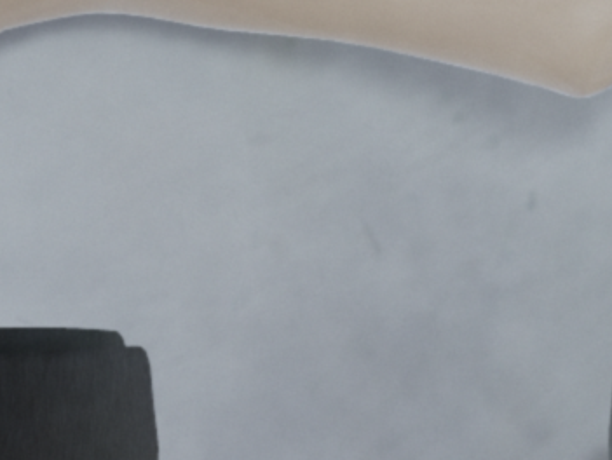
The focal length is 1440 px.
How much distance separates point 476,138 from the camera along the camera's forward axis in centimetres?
30.4

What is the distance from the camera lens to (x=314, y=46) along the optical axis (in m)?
0.300

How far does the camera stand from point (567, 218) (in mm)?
306

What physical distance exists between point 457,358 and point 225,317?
0.049 meters

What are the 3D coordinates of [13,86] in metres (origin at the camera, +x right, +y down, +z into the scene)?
(-0.057, -0.028, 0.286)

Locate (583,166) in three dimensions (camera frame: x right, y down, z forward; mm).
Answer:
(60, -14, 308)

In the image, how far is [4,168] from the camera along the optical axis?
283 mm

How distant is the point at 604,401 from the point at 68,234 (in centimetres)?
11.6

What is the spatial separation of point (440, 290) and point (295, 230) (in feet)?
0.107

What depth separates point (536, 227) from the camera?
30.4 centimetres

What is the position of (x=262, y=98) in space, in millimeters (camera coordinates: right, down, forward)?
(-9, -27, 296)

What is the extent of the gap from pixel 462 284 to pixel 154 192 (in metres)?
0.066

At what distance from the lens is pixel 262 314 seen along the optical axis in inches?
11.39

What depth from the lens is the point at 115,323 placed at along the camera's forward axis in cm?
28.3

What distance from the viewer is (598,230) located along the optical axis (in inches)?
12.08

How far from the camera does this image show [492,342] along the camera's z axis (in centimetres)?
29.8
